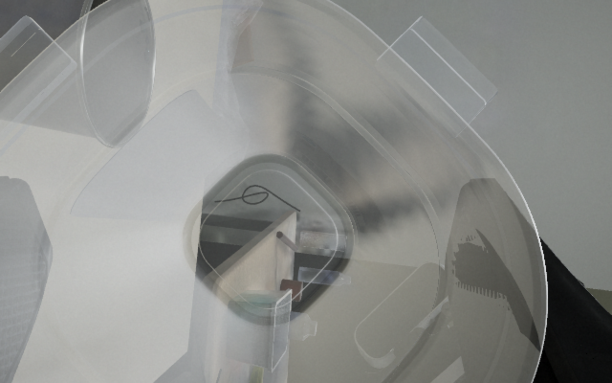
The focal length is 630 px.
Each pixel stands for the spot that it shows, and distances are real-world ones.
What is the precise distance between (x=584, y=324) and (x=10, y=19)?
280 millimetres

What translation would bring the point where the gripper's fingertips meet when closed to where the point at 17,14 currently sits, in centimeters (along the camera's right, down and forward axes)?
(-11.9, -8.5, 16.5)

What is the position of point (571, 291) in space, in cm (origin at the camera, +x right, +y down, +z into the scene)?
(3.6, 1.4, 8.5)

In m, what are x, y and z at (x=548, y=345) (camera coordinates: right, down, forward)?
(0.030, 0.019, 0.077)

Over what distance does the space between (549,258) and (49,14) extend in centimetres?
25.6

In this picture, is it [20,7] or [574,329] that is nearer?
[574,329]

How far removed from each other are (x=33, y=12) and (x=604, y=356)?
278 mm

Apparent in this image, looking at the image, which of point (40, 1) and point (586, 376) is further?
point (40, 1)

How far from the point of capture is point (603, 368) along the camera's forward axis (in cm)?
7.3

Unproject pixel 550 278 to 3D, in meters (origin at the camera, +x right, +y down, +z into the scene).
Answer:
(0.034, 0.012, 0.088)

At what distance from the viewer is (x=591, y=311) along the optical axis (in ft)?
0.27

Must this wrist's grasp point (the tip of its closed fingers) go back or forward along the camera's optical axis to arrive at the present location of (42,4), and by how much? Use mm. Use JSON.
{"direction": "forward", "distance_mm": 165}

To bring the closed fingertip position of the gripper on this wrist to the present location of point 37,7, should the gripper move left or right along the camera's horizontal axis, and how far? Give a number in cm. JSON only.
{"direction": "left", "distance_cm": 10.9}

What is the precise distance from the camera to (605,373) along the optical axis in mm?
73

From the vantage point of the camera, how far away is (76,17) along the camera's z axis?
0.28 m

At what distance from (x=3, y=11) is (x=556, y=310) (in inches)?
11.11

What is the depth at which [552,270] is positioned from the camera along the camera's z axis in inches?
3.51

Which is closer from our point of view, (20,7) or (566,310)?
(566,310)

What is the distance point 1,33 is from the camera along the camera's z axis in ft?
0.93

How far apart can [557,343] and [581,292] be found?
0.01 metres

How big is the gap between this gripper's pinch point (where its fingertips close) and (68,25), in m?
0.20

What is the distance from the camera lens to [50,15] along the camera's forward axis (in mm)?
279

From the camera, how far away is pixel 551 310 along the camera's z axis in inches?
3.23

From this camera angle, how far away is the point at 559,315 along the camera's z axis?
0.267 feet
